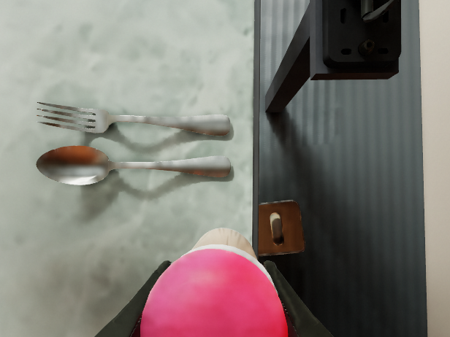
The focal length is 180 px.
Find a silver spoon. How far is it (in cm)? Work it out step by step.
Pixel: (63, 165)
Endpoints: (35, 164), (230, 164)
Apparent size = 230 - 35 = 195 px
Physical size ≈ 19.0 cm
Distance from the camera = focal length · physical size / apparent size = 180 · 19.0 / 195 = 17.5 cm
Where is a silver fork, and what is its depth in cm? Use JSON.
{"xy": [213, 122], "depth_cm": 18.8}
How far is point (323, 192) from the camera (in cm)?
50.1
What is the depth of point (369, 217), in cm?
50.1
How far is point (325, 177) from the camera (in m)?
0.50
